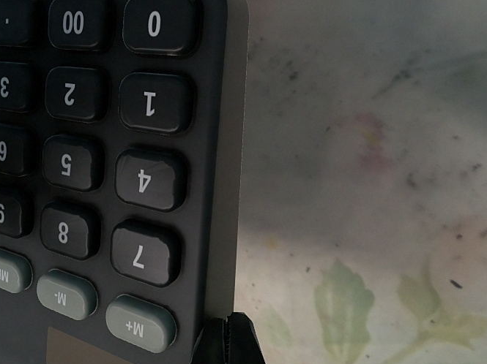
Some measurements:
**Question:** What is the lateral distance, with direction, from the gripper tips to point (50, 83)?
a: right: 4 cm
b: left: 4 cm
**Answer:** b

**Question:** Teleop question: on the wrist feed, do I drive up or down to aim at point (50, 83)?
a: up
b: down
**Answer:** a

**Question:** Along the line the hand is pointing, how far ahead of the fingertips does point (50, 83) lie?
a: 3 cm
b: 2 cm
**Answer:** a

